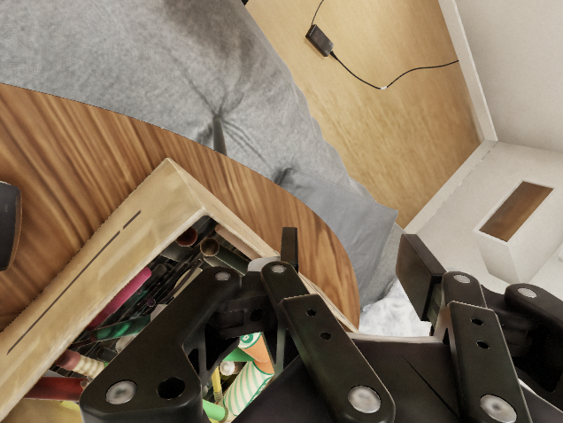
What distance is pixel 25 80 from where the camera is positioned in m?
0.58

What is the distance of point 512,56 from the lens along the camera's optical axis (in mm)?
1442

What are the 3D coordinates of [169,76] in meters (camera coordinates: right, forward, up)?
(-0.221, 0.683, 0.266)

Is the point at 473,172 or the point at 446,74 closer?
the point at 446,74

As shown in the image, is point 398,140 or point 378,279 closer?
point 378,279

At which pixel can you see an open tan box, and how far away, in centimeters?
[129, 226], 22.5 centimeters

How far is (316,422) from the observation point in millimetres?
68

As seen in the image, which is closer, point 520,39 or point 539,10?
point 539,10

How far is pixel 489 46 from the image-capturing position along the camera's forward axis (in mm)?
1481

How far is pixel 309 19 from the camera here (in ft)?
4.07

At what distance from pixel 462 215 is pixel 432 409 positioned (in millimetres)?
1896

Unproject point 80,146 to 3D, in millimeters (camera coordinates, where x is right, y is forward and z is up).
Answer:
(-141, 242, 45)

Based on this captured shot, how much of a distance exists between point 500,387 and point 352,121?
1495mm

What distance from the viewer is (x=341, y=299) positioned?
0.43m

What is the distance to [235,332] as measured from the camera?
11.6cm

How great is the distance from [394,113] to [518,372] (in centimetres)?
160.7

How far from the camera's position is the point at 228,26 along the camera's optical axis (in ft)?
2.37

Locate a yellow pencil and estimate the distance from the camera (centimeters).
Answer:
(217, 397), 33.1 centimeters

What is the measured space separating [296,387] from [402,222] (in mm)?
1901
